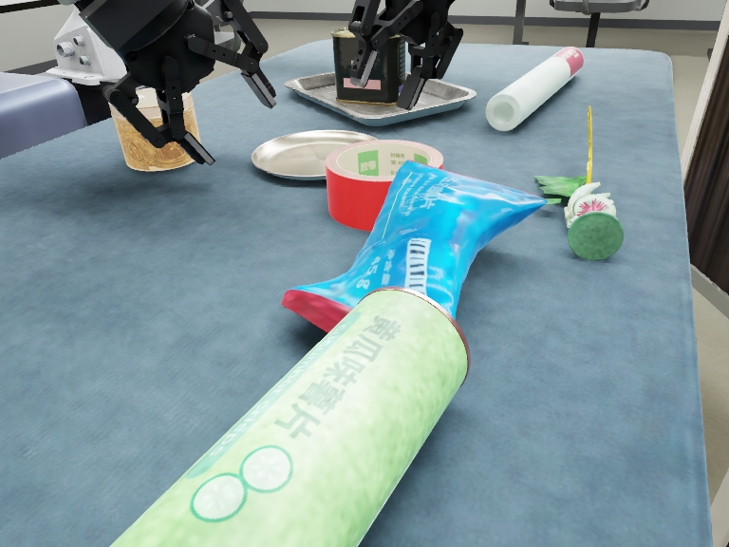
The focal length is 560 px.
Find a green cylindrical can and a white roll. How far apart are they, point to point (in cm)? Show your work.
Green cylindrical can: pixel (399, 383), depth ≈ 22.4 cm
White roll: pixel (567, 66), depth ≈ 77.9 cm
Offset in the image plane ≈ 42.8 cm
Depth offset = 77.9 − 22.4 = 55.5 cm
Total distance = √(offset in the image plane² + depth offset²) = √(42.8² + 55.5²) = 70.1 cm
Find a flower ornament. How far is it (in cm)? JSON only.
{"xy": [607, 236], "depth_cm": 39.5}
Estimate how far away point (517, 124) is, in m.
0.647
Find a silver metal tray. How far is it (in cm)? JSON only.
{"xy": [452, 96], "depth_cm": 77.1}
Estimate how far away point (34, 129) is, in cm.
83.1
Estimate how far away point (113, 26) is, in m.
0.368
